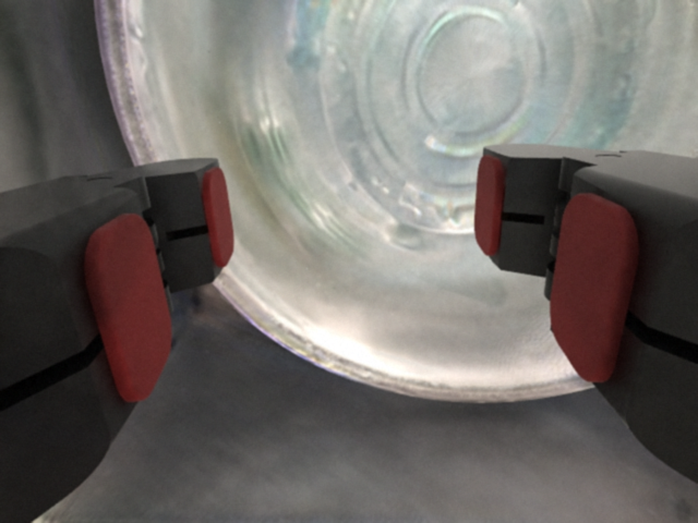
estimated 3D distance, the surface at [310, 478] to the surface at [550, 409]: 19.9 centimetres.
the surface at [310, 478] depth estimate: 25.7 centimetres.
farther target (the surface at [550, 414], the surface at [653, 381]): The surface at [550, 414].
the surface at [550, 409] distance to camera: 32.3 centimetres.
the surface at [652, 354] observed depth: 6.2 centimetres.
